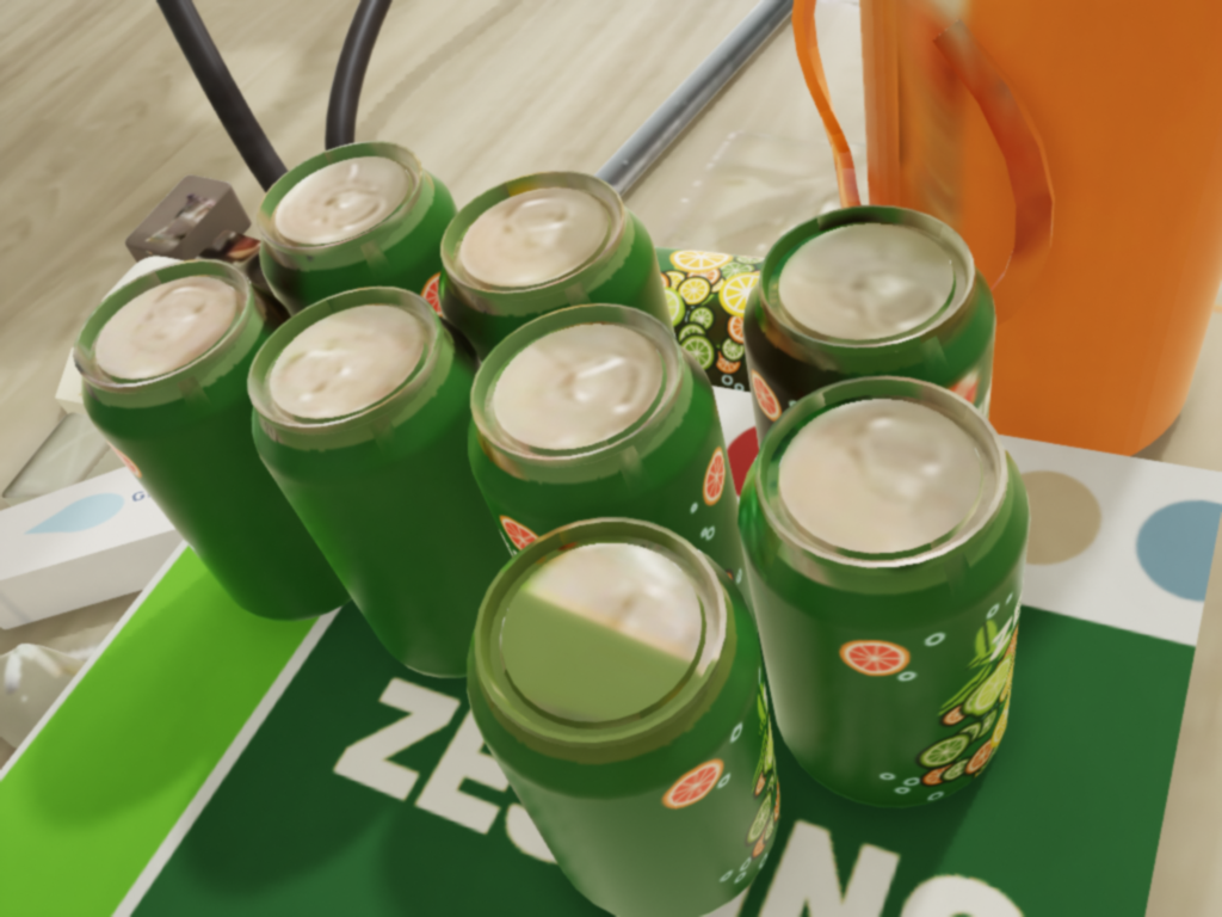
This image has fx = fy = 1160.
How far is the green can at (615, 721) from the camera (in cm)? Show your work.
Real size ≈ 6.3 cm
Edges: (483, 740), (767, 701)
Apparent size = √((767 - 483)² + (740 - 701)²) = 287 px
Distance from the camera = focal length · real size / apparent size = 1160 · 6.3 / 287 = 25.5 cm
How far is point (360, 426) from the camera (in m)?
0.298
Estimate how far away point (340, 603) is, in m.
0.401
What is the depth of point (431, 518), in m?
0.319
